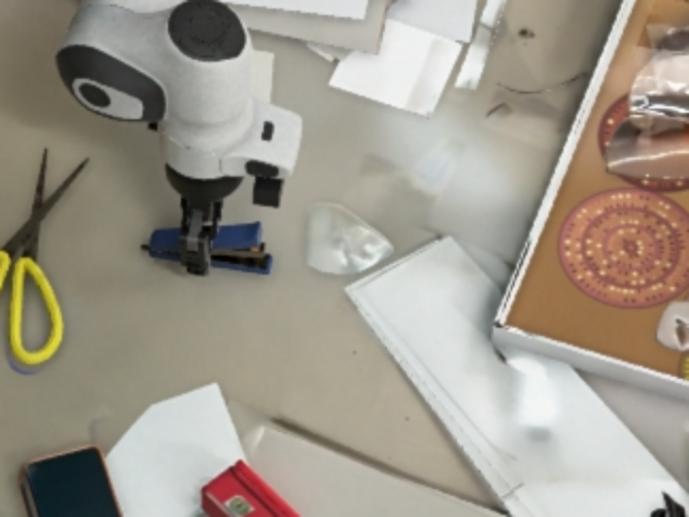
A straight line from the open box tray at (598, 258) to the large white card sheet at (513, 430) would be 0.7 feet long.
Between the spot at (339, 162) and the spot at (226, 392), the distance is 0.9 feet.
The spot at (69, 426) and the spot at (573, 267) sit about 1.7 feet from each other.
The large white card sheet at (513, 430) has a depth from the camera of 14.5 feet.
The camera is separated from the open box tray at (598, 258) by 14.8 feet.
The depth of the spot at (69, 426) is 14.5 feet.
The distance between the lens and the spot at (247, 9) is 15.3 feet.
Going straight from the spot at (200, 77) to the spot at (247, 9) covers 1.5 feet.
